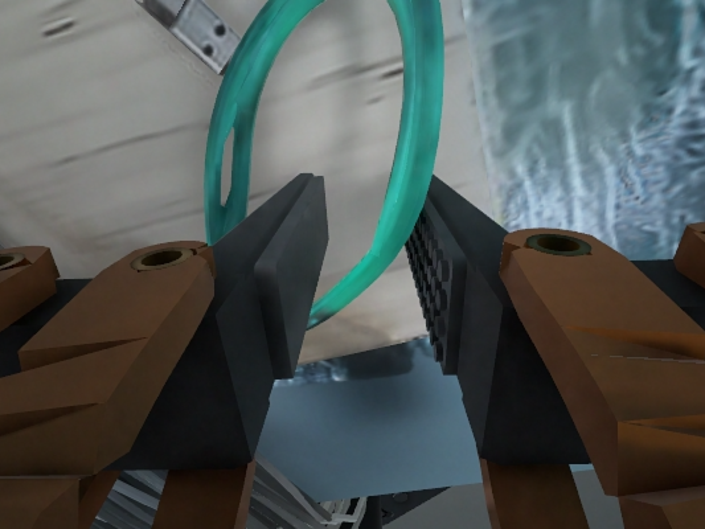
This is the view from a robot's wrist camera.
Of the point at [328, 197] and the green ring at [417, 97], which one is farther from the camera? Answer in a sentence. That's the point at [328, 197].
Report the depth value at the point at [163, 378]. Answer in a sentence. It's 2.6cm away.
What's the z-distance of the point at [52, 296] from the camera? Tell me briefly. About 4.1cm.
